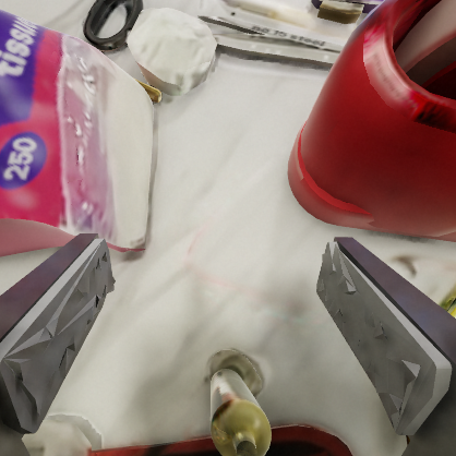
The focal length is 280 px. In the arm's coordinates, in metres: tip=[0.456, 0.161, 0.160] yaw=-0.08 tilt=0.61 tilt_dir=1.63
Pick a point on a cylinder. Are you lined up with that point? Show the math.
Cylinder: at (229, 369)
Where the gripper would land if lowered vertically: (228, 282)
Offset right in the image ≈ 0.000 m
Offset up in the image ≈ -0.050 m
Image right, in the arm's axes = (cos(yaw), sin(yaw)) = (cos(-0.08), sin(-0.08)) = (0.997, -0.080)
Image up, in the arm's axes = (-sin(yaw), cos(yaw)) = (0.080, 0.997)
Move = offset right × image right + offset up × image up = 0.000 × (0.997, -0.080) + (-0.050) × (0.080, 0.997) = (-0.004, -0.050) m
Goal = tip + move = (0.456, 0.161) + (-0.004, -0.050) = (0.452, 0.111) m
Distance to move = √((-0.004)² + (-0.050)²) = 0.050 m
Lined up (within 0.02 m)? 0.050 ≥ 0.02, so no
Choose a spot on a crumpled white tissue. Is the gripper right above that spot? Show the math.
Crumpled white tissue: at (176, 57)
Where the gripper would land if lowered vertically: (228, 282)
Offset right in the image ≈ -0.032 m
Offset up in the image ≈ 0.131 m
Image right, in the arm's axes = (cos(yaw), sin(yaw)) = (cos(-0.08), sin(-0.08)) = (0.997, -0.080)
Image up, in the arm's axes = (-sin(yaw), cos(yaw)) = (0.080, 0.997)
Move = offset right × image right + offset up × image up = -0.032 × (0.997, -0.080) + 0.131 × (0.080, 0.997) = (-0.021, 0.133) m
Goal = tip + move = (0.456, 0.161) + (-0.021, 0.133) = (0.435, 0.294) m
Distance to move = √((-0.021)² + 0.133²) = 0.135 m
Lined up (within 0.02 m)? 0.135 ≥ 0.02, so no
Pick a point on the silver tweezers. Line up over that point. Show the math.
Silver tweezers: at (238, 43)
Where the gripper would land if lowered vertically: (228, 282)
Offset right in the image ≈ 0.004 m
Offset up in the image ≈ 0.148 m
Image right, in the arm's axes = (cos(yaw), sin(yaw)) = (cos(-0.08), sin(-0.08)) = (0.997, -0.080)
Image up, in the arm's axes = (-sin(yaw), cos(yaw)) = (0.080, 0.997)
Move = offset right × image right + offset up × image up = 0.004 × (0.997, -0.080) + 0.148 × (0.080, 0.997) = (0.016, 0.147) m
Goal = tip + move = (0.456, 0.161) + (0.016, 0.147) = (0.472, 0.308) m
Distance to move = √(0.016² + 0.147²) = 0.148 m
Lined up already (within 0.02 m)? 0.148 ≥ 0.02, so no
